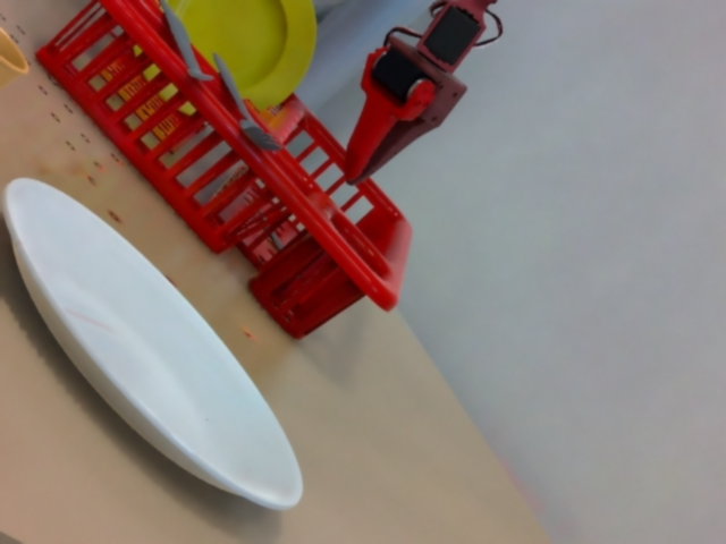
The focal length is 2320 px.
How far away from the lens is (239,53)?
1614 millimetres

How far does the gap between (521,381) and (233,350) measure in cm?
56.1

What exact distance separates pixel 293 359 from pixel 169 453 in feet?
1.228

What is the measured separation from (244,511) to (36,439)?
18.1 cm

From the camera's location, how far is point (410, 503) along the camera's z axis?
1351 millimetres

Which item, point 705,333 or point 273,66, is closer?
point 273,66

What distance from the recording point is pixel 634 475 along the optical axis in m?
1.700

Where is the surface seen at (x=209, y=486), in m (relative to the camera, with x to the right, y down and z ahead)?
(-0.069, 0.097, 1.049)

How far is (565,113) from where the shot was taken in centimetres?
188.3

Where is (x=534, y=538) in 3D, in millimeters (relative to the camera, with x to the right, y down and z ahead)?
(117, 182, 1581)

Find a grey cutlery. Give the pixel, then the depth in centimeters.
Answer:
[250,127], 134.3 centimeters

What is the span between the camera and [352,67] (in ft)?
6.210

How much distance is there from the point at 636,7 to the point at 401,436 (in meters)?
0.570

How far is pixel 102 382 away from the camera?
3.225 ft

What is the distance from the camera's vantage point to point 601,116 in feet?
6.110

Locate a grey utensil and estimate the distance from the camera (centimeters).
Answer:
(175, 27), 141.0 centimeters

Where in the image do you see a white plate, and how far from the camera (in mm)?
(140, 332), 1125 mm

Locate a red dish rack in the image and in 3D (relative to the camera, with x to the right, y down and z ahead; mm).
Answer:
[335, 266], at (-17, -3, 1385)

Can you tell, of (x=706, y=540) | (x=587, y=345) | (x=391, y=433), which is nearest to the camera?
(x=391, y=433)

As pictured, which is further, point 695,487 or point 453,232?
point 453,232

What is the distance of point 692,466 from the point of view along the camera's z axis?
1677 mm
